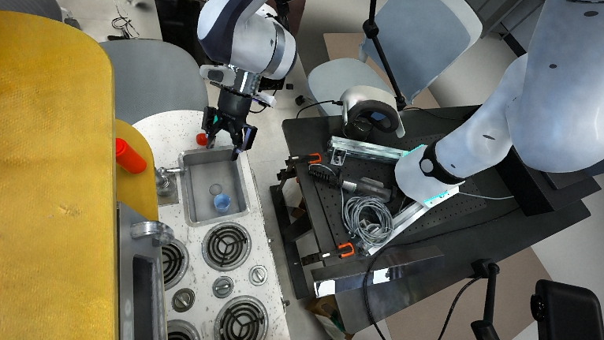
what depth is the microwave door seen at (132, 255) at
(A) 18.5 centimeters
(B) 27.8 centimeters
B
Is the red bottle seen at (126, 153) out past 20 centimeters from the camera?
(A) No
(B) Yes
B
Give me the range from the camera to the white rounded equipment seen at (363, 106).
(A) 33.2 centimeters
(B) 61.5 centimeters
B
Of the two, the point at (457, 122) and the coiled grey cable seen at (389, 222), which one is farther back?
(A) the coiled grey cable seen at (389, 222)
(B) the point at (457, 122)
B
